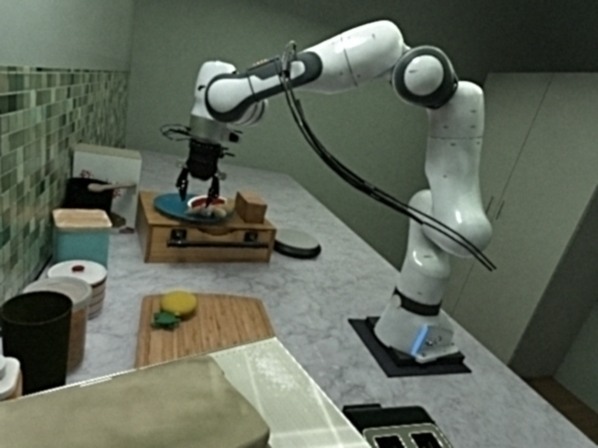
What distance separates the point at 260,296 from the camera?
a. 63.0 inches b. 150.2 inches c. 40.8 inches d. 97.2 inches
c. 40.8 inches
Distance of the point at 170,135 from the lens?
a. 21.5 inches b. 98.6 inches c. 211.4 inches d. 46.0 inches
b. 98.6 inches
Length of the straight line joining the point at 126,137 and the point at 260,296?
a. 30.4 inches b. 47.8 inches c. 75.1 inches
c. 75.1 inches
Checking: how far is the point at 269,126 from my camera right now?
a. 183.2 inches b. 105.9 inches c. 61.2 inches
b. 105.9 inches
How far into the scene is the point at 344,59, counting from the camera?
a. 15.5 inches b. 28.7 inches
b. 28.7 inches
